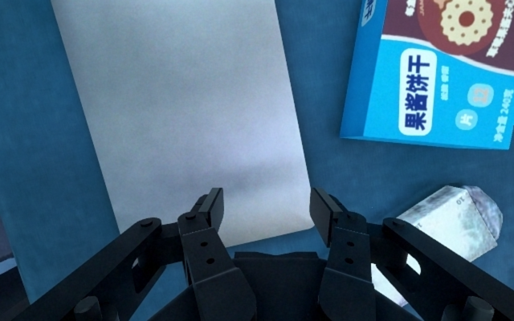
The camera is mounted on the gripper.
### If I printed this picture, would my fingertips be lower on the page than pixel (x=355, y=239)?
No.

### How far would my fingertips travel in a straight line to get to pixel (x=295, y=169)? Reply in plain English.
About 82 mm.

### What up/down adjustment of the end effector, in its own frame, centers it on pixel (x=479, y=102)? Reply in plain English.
It's 70 mm up.

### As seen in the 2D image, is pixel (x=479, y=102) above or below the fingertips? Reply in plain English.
Pixel (x=479, y=102) appears above the fingertips in the 2D image.

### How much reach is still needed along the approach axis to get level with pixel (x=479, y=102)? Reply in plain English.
That'd be 58 mm.

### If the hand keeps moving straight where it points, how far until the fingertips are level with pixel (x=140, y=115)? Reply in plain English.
That'd be 78 mm.

